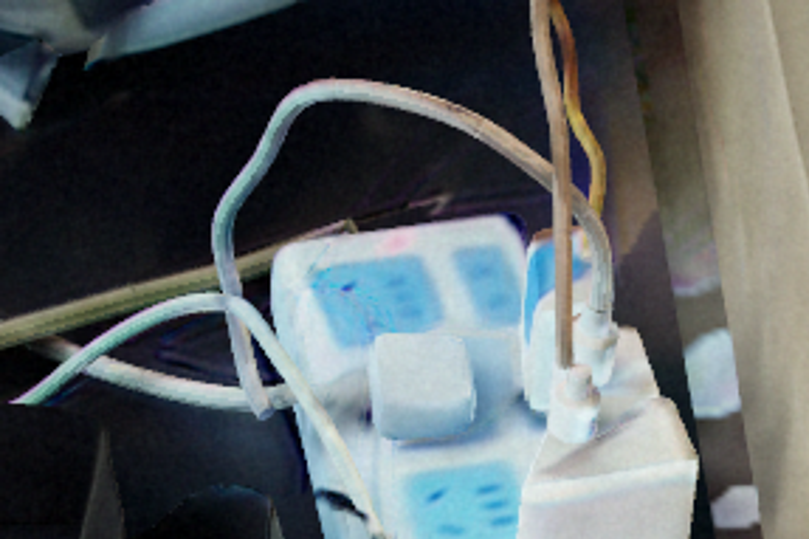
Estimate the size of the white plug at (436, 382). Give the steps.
Real size: about 2.8 cm
Edges: (369, 388), (473, 380)
Size in the image = sqrt((473 - 369)^2 + (388 - 380)^2) = 104 px
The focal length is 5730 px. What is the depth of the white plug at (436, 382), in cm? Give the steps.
Depth = focal length * real size / size in the image = 5730 * 2.8 / 104 = 154.3 cm
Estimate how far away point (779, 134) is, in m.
1.514
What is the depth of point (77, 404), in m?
1.556
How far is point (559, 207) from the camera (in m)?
1.435
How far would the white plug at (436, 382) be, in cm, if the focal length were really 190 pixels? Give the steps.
Depth = focal length * real size / size in the image = 190 * 2.8 / 104 = 5.1 cm
